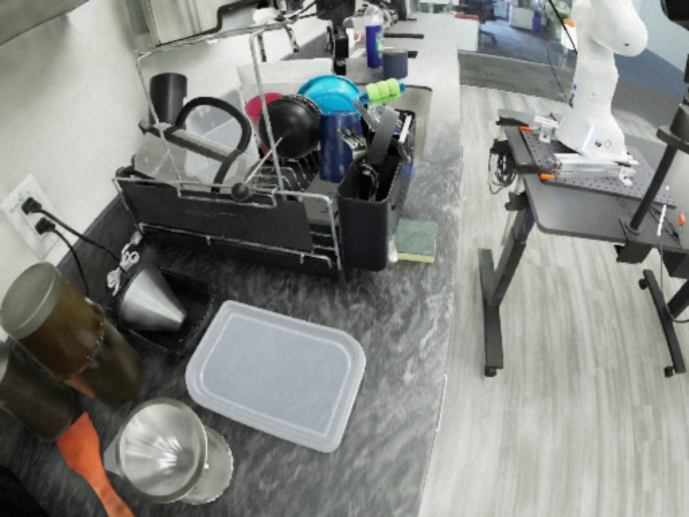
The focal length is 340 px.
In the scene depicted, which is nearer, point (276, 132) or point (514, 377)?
point (276, 132)

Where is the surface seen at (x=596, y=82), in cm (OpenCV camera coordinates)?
(58.4, -40.7, 56.9)

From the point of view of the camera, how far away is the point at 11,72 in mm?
272

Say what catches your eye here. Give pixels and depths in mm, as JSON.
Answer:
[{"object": "brown translucent canister", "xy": [117, 374], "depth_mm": 352}, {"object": "footed metal cone", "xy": [148, 451], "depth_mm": 288}, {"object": "translucent plastic tray lid", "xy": [298, 370], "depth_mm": 408}, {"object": "black dish rack", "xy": [269, 220], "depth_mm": 421}, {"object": "orange scraper", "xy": [86, 458], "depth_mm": 317}]

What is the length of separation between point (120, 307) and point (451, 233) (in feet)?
1.682

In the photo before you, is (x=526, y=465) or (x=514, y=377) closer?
(x=526, y=465)

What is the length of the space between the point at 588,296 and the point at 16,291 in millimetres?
1952

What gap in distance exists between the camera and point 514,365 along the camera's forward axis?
1234 millimetres

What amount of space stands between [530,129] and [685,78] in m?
0.783

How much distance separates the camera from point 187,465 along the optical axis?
1.001 ft

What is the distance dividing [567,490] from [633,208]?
995 millimetres

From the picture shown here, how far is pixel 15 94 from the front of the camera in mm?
293

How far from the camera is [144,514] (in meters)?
0.279

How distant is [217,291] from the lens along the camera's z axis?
50.5 cm

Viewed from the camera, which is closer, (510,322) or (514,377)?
(514,377)

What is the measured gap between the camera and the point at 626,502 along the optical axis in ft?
2.443

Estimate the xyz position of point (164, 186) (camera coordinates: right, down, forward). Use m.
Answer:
(-0.261, -0.105, 0.445)

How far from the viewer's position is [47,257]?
41.3 cm
